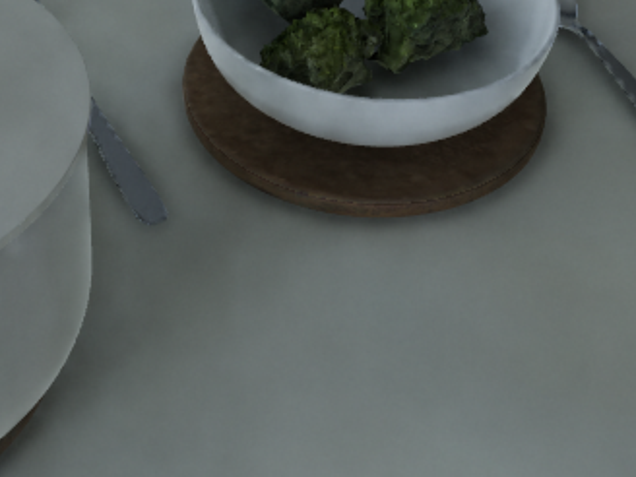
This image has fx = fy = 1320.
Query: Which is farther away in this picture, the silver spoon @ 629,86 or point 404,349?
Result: The farther one is the silver spoon @ 629,86.
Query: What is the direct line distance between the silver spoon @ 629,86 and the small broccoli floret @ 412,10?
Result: My estimate is 13.5 cm.
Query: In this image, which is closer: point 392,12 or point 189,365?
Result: Point 189,365, by the look of it.
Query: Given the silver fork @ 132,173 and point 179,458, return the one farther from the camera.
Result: The silver fork @ 132,173 is further away.
